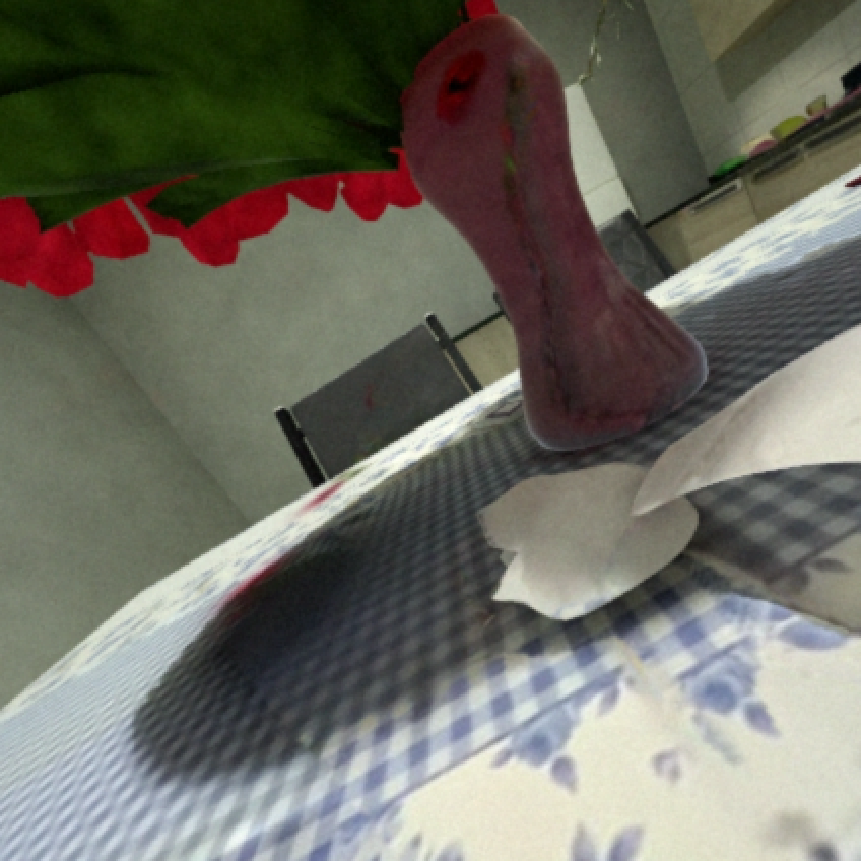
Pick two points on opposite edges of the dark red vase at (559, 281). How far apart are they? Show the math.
Real span ≈ 23.6 cm
Edges: (437, 44), (636, 430)
Span in pixels = √((636 - 437)² + (430 - 44)²) = 434 px
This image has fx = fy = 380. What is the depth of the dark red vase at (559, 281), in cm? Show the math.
Depth = focal length · real span / span in pixels = 380 · 23.6 / 434 = 20.7 cm
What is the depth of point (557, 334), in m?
0.241
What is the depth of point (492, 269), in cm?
25.5
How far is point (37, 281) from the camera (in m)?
0.253
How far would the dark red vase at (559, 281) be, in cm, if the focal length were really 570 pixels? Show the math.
Depth = focal length · real span / span in pixels = 570 · 23.6 / 434 = 31.0 cm
